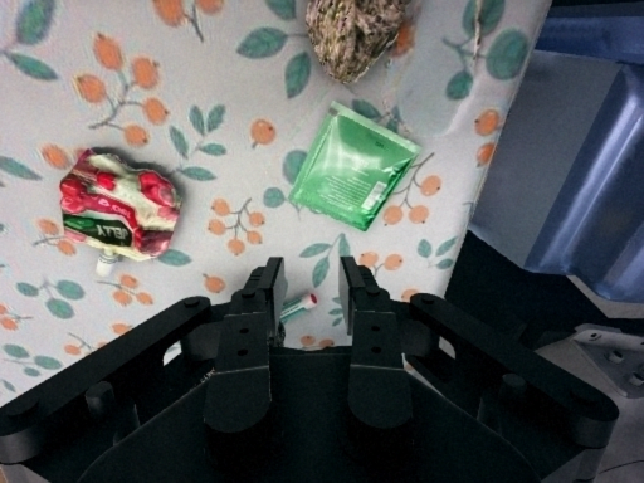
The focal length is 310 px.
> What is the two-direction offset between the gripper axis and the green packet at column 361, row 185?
4.7 centimetres to the right, 2.3 centimetres up
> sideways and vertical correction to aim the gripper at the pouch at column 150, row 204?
14.2 centimetres to the left, 1.0 centimetres up
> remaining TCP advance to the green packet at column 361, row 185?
15.5 centimetres
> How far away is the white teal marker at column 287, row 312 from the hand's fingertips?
24.2 centimetres
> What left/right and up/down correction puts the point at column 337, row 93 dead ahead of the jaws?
2.2 centimetres to the right, 10.0 centimetres up
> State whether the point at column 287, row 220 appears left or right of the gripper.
left
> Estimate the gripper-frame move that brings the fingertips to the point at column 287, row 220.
2.6 centimetres to the left, 1.6 centimetres down, 17.7 centimetres forward
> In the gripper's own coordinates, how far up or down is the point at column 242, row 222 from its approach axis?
1.7 centimetres down
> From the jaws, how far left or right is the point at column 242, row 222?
7.3 centimetres to the left
